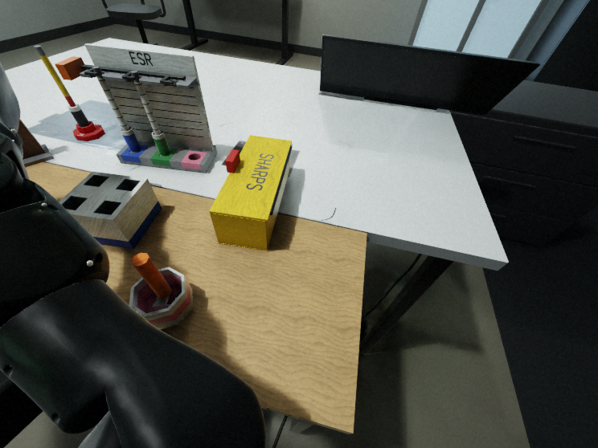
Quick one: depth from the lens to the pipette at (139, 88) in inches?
Approximately 16.7 inches.
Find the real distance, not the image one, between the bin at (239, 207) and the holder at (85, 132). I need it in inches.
I get 19.0 inches.
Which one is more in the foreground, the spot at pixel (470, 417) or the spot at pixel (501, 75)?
The spot at pixel (501, 75) is closer to the camera.
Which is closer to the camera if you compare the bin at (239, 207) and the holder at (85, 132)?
Pretty sure it's the bin.
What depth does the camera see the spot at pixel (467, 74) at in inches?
Maybe 26.3 inches.
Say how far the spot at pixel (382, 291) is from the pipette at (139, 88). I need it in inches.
It's about 45.4 inches.
